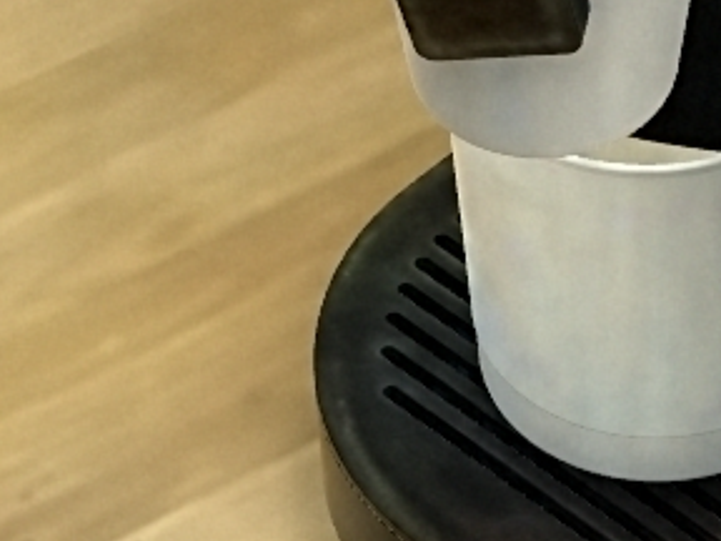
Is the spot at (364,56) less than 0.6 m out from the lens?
no

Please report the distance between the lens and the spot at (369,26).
about 1.34 m

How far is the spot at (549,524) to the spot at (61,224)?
about 0.14 m

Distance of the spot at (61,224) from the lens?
about 1.31 m

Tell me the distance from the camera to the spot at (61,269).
about 1.31 m

